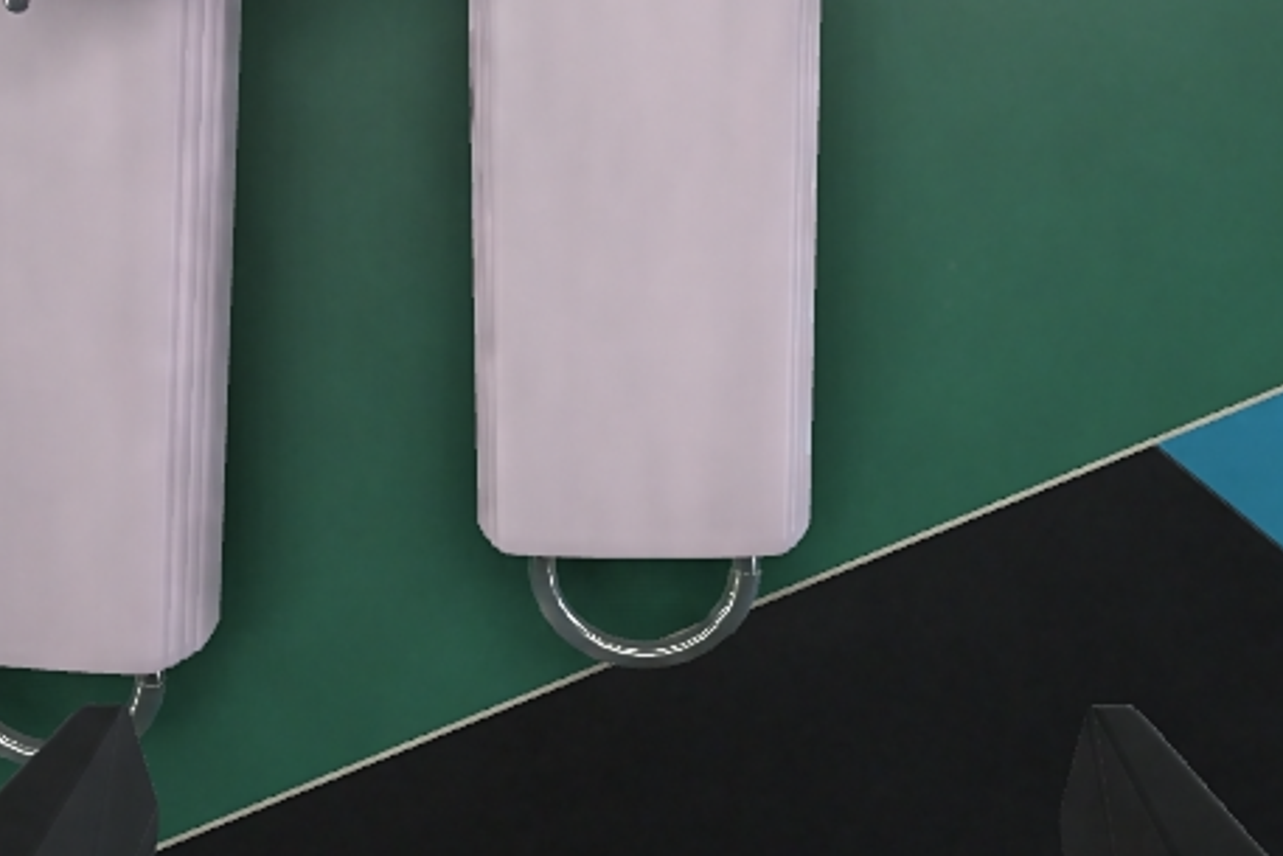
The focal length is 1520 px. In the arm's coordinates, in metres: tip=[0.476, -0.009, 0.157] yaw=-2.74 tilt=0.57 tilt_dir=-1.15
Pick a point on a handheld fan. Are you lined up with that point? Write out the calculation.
Handheld fan: pixel (590, 419)
Going straight down, the gripper lands at: (625, 515)
Error right in the image: about -0.004 m
Error up in the image: about 0.011 m
Image right, in the arm's axes = (cos(yaw), sin(yaw)) = (cos(-2.74), sin(-2.74)) = (-0.920, -0.391)
Image up, in the arm's axes = (-sin(yaw), cos(yaw)) = (0.391, -0.920)
Move = error right * image right + error up * image up = -0.004 * (-0.920, -0.391) + 0.011 * (0.391, -0.920) = (0.008, -0.009) m
Goal = tip + move = (0.476, -0.009) + (0.008, -0.009) = (0.484, -0.018) m
Length of the move = sqrt(0.008^2 + (-0.009)^2) = 0.012 m
Lined up (within 0.02 m)? 0.012 < 0.02, so yes
